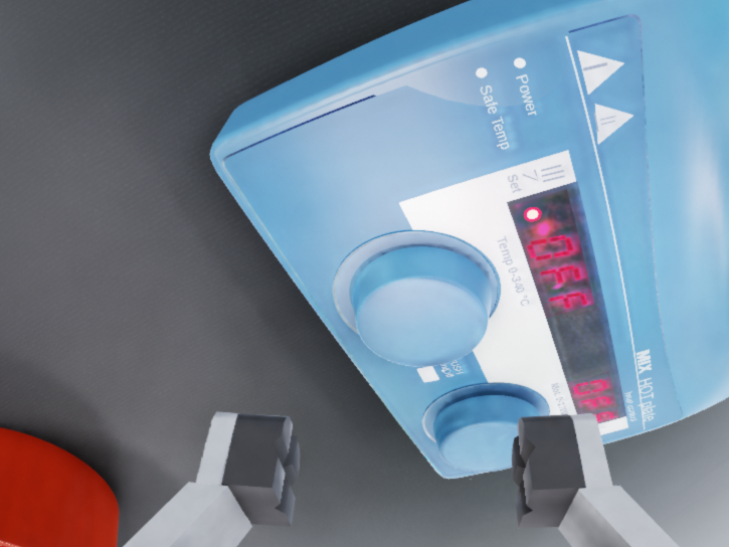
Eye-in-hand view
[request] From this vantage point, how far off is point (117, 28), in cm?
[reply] 12.4
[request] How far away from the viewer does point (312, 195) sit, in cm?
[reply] 12.5
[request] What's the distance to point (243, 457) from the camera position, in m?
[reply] 0.097
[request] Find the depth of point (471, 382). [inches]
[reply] 6.5
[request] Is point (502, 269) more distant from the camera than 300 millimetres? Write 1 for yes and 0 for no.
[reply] 0
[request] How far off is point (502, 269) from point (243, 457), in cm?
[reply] 7.6
